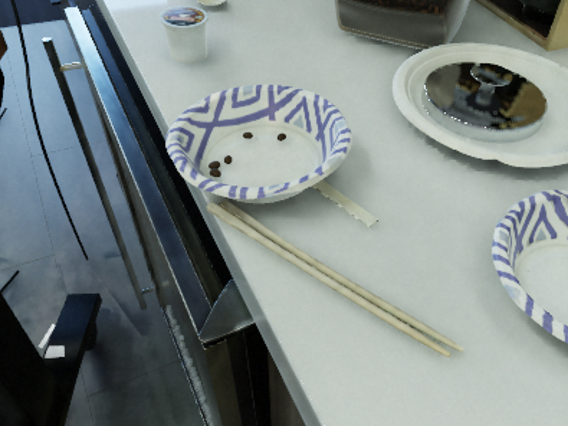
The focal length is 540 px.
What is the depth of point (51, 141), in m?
1.79
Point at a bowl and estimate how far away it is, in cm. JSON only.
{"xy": [236, 110], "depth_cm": 49.2}
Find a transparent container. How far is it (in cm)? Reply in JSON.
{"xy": [380, 0], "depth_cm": 58.2}
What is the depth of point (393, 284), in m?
0.40
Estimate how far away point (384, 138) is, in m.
0.52
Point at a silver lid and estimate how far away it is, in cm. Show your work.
Location: (491, 100)
Opposite edges: (424, 82), (543, 121)
Span in pixels = sqrt((543 - 424)^2 + (121 - 82)^2) = 125 px
True span ≈ 12.7 cm
Depth = focal length * true span / span in pixels = 540 * 12.7 / 125 = 54.9 cm
